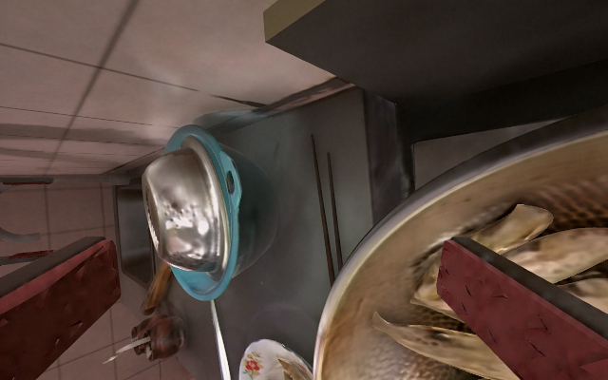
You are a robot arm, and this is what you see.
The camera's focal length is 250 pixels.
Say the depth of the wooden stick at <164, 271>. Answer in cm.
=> It's about 60 cm away.
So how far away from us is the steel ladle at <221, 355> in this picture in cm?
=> Depth: 47 cm.
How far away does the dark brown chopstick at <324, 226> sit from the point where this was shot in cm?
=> 30 cm, roughly.
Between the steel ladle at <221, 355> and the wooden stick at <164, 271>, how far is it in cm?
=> Estimated: 25 cm.
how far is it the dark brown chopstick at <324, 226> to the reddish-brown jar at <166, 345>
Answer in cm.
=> That's roughly 51 cm.
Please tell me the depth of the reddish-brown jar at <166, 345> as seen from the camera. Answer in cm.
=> Maybe 56 cm.
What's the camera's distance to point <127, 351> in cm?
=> I'd say 107 cm.
